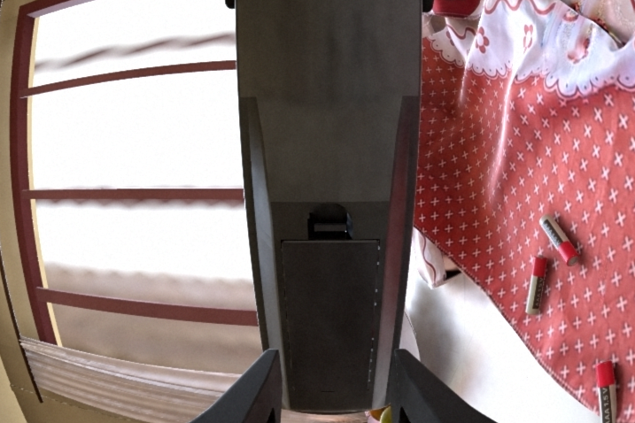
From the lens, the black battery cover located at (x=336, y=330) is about 4.0 inches away.
